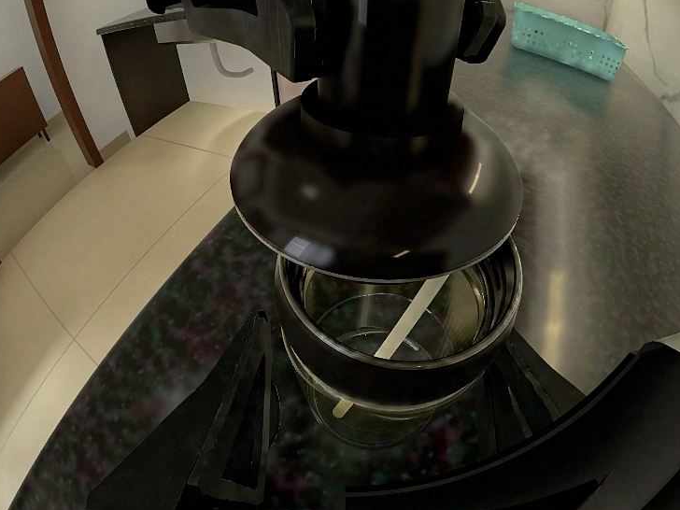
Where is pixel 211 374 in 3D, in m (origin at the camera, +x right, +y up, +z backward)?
(-0.034, -0.032, -0.081)

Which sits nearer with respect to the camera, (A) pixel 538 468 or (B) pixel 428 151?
(A) pixel 538 468

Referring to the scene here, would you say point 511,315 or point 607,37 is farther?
point 607,37

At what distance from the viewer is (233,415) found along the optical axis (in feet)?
0.24

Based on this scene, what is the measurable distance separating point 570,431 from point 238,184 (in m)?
0.05

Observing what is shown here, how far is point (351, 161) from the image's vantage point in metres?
0.05

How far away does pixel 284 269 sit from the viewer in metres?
0.07

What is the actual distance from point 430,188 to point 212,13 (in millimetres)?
68

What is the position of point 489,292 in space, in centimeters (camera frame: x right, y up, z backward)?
(3.8, -1.0, -7.9)

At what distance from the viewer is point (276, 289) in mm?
72

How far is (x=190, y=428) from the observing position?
64 mm

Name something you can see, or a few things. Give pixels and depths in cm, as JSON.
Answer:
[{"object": "teal plastic basket", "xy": [543, 18], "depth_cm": 45.0}, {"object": "black lid", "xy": [371, 141], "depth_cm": 4.3}]

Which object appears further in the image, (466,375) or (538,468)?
(466,375)

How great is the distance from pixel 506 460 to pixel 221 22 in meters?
0.09

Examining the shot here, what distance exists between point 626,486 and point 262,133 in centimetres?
6.9

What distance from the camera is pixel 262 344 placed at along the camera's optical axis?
0.336 ft

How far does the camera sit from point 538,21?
1.514 ft

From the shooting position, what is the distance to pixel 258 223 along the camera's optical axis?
4.8cm
